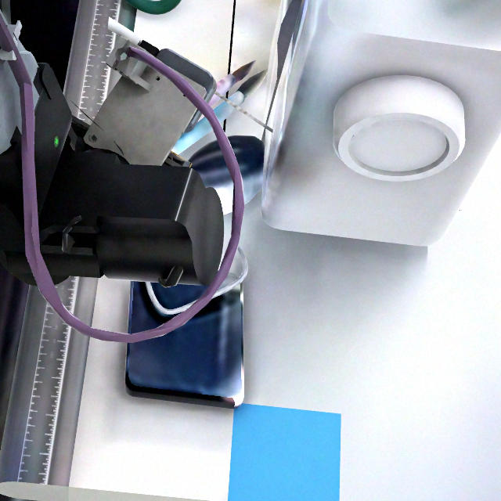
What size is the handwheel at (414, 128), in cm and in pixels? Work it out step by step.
Physical span ≈ 7.5 cm
Edge pixels: (333, 128), (464, 128)
Span in pixels = 464 − 333 = 131 px
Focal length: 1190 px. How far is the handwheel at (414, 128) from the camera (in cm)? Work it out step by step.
Distance = focal length × physical span / span in pixels = 1190 × 7.5 / 131 = 68.1 cm
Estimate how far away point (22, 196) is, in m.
0.616
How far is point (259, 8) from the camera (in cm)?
95.3
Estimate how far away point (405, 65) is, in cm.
66.7
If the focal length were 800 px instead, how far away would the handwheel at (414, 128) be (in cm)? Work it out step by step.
Distance = focal length × physical span / span in pixels = 800 × 7.5 / 131 = 45.8 cm
